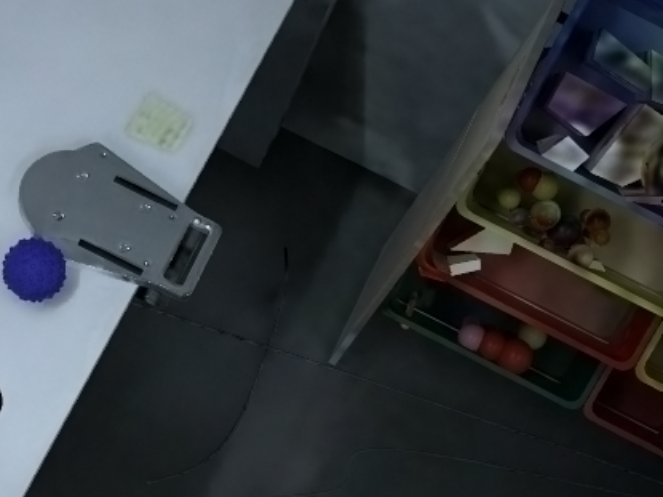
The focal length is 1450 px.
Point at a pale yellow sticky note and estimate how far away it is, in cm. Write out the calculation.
Location: (162, 115)
Edges: (136, 112), (182, 139)
Size in pixels = √((182 - 136)² + (139 - 112)²) = 53 px
Actual size ≈ 7.7 cm
Depth = focal length × actual size / size in pixels = 1450 × 7.7 / 53 = 210.7 cm
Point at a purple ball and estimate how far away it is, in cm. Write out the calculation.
Location: (32, 266)
Edges: (9, 247), (58, 290)
Size in pixels = √((58 - 9)² + (290 - 247)²) = 65 px
Actual size ≈ 8.5 cm
Depth = focal length × actual size / size in pixels = 1450 × 8.5 / 65 = 189.6 cm
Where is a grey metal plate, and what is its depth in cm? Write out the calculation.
Location: (155, 253)
Edges: (28, 166), (197, 282)
Size in pixels = √((197 - 28)² + (282 - 166)²) = 205 px
Actual size ≈ 28.4 cm
Depth = focal length × actual size / size in pixels = 1450 × 28.4 / 205 = 200.9 cm
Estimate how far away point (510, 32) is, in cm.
242.1
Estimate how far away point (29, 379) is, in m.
1.92
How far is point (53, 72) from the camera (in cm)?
208.0
